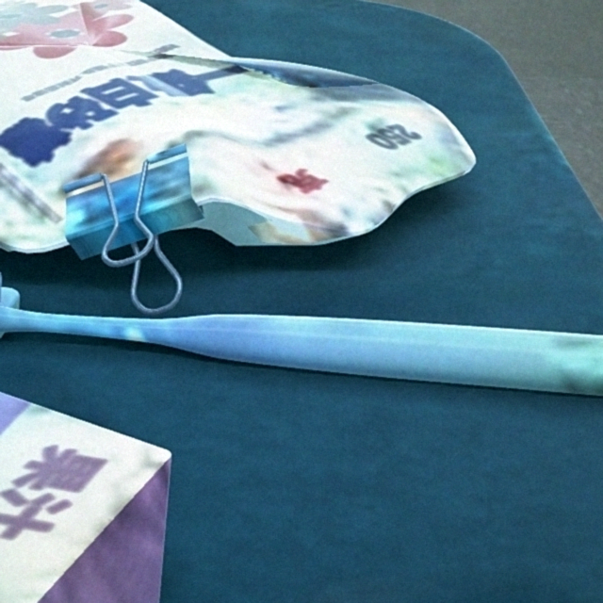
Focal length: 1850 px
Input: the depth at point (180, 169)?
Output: 46.0cm.
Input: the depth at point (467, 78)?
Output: 61.8cm.
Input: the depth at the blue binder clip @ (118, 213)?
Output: 45.5cm.
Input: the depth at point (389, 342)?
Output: 44.3cm.
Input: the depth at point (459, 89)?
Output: 60.9cm.
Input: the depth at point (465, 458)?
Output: 42.2cm.
